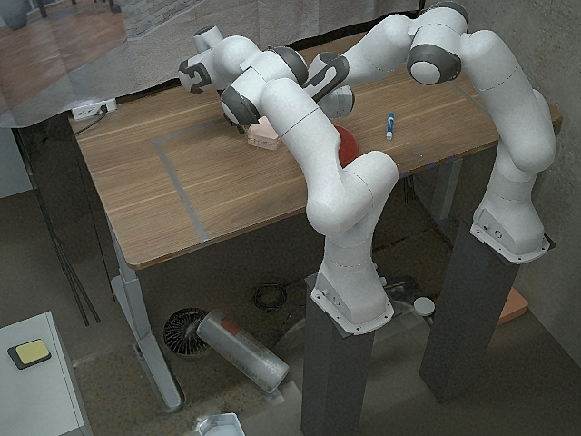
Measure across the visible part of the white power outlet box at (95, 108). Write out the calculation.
True size ≈ 14.2 cm
Edges: (72, 115), (116, 103)
Size in pixels = √((116 − 72)² + (115 − 103)²) = 46 px
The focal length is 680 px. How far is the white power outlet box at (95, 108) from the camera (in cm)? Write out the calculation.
Depth = focal length × true size / size in pixels = 680 × 14.2 / 46 = 209.9 cm
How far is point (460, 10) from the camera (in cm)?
156.7
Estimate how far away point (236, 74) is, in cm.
160.6
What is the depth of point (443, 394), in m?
2.439
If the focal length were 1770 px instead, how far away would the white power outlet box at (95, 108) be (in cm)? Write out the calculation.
Depth = focal length × true size / size in pixels = 1770 × 14.2 / 46 = 546.4 cm
